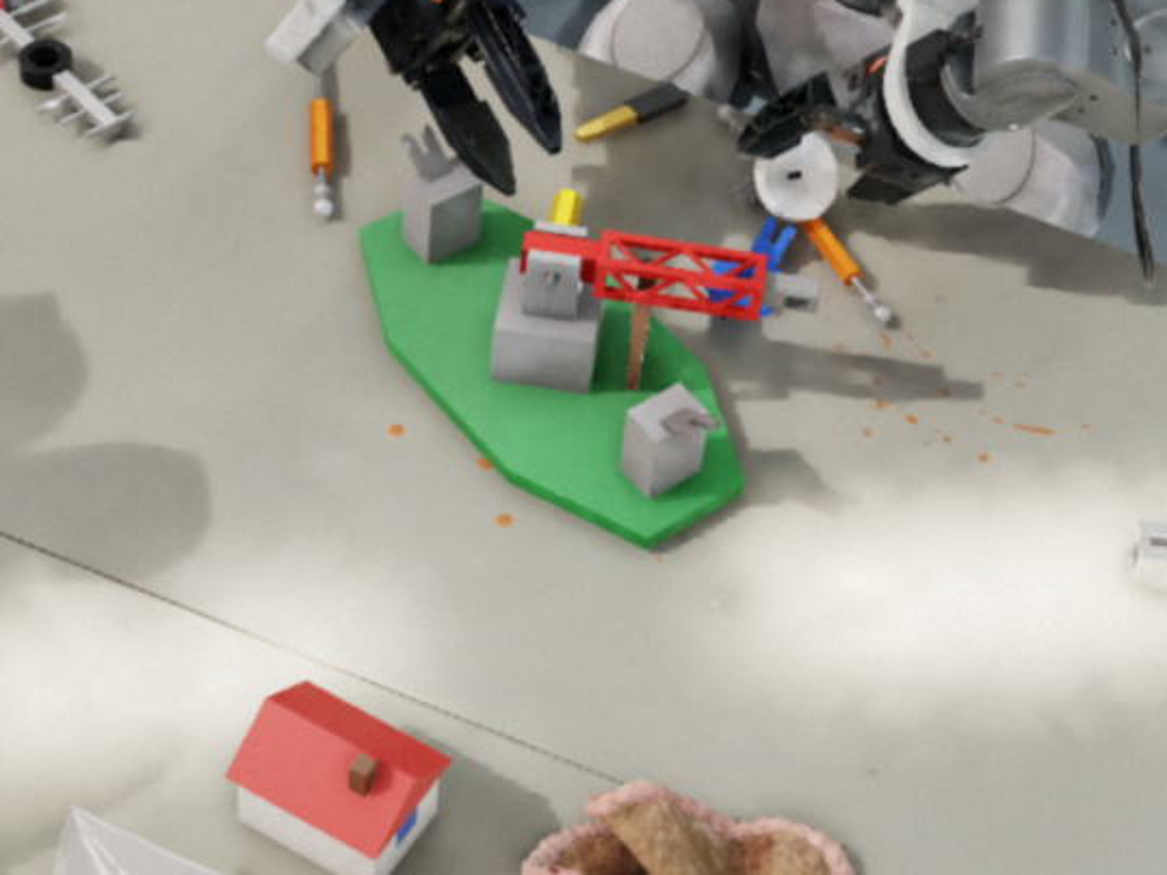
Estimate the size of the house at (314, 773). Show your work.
True size ~ 8.2 cm
Edges: (245, 735), (421, 831)
Size in the image = sqrt((421 - 245)**2 + (831 - 735)**2) = 200 px
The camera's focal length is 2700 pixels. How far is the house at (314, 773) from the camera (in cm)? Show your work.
Depth = focal length * true size / size in the image = 2700 * 8.2 / 200 = 110.7 cm
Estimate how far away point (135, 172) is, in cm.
132.1
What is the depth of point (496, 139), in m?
1.27
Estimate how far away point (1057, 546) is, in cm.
124.5
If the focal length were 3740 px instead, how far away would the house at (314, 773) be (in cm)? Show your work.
Depth = focal length * true size / size in the image = 3740 * 8.2 / 200 = 153.3 cm
